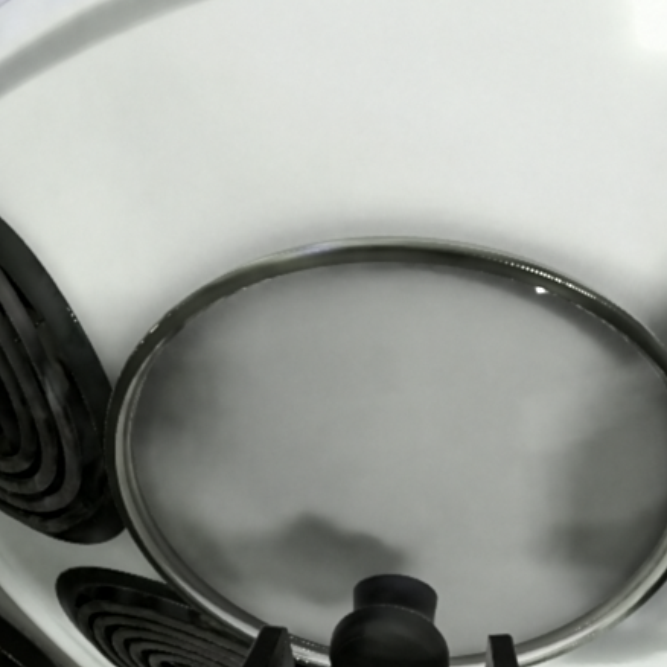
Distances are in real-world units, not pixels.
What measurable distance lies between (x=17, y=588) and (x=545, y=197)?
42.6 centimetres

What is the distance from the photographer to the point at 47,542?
233 millimetres

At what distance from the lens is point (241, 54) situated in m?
0.106

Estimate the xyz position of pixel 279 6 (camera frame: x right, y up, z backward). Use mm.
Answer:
(-18, 82, -99)

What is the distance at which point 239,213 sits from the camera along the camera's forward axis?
0.410ft

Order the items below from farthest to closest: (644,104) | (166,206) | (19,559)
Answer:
(19,559) > (166,206) > (644,104)

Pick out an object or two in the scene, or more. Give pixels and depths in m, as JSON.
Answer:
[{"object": "glass lid", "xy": [326, 379], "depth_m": 0.118}, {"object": "black frying pan", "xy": [11, 646], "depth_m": 0.310}]

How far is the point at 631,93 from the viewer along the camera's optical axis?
3.52 inches

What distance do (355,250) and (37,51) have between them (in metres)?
0.120

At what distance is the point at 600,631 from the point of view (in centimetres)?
16.1

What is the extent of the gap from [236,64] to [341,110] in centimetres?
3.2

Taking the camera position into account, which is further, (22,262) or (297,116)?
(22,262)

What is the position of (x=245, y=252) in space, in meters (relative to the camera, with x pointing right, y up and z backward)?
(-0.025, 0.022, -0.129)

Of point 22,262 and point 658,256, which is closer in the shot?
point 658,256

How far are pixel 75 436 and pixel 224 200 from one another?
113 millimetres

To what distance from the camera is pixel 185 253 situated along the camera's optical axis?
0.133 meters

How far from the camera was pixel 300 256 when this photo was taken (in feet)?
0.363

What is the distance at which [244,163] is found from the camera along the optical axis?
0.389 ft
